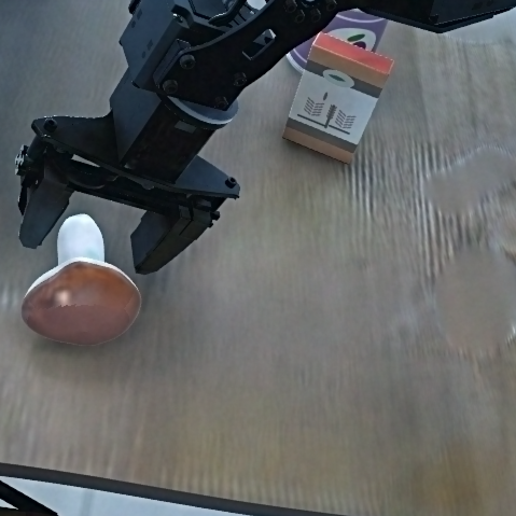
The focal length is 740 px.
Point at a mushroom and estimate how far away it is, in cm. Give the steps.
Location: (102, 303)
Edges: (52, 269), (137, 313)
Span in pixels = √((137 - 52)² + (313 - 269)²) = 96 px
True span ≈ 4.5 cm
Depth = focal length × true span / span in pixels = 740 × 4.5 / 96 = 34.7 cm
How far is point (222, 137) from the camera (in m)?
0.472
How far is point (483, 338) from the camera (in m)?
0.413
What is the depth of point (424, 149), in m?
0.499
